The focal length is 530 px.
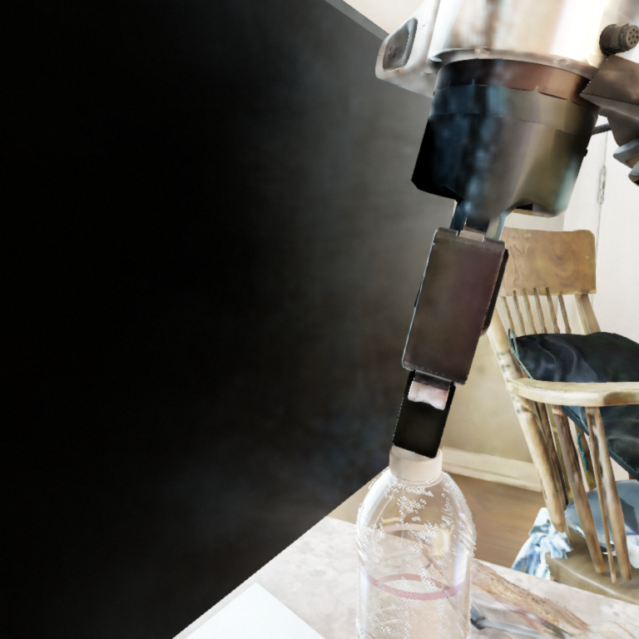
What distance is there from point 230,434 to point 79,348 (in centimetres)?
10.9

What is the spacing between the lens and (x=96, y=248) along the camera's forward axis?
0.205m

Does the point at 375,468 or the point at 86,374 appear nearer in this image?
the point at 86,374

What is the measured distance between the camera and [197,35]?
229 mm

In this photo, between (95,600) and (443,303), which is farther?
(95,600)

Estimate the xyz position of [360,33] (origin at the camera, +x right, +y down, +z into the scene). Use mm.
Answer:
(26, -182, 336)

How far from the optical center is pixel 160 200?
22.7 centimetres

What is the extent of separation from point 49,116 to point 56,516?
0.495 feet

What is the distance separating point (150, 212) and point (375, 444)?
1.004 ft

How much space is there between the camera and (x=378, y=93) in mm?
366

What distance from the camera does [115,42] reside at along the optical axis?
7.79 inches

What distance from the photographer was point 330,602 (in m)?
0.454

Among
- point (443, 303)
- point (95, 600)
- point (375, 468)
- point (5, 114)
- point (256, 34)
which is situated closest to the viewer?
point (5, 114)

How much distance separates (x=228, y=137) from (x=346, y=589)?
0.400 m

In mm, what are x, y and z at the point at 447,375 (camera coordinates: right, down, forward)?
(51, 22, 211)

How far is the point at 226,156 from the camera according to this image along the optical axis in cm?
25.5

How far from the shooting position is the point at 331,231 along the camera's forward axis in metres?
0.344
